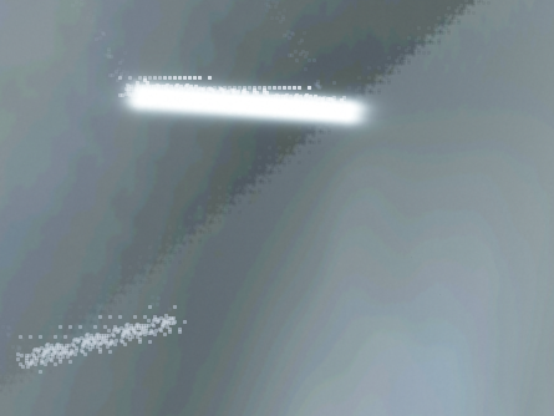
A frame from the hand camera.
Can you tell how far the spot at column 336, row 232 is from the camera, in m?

0.247 m

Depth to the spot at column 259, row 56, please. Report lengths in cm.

21.8 cm

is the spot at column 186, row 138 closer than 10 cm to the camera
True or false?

false

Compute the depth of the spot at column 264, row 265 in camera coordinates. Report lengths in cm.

22.8 cm

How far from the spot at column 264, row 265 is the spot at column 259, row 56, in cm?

3.7 cm

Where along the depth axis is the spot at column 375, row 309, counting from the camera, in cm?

26.4 cm

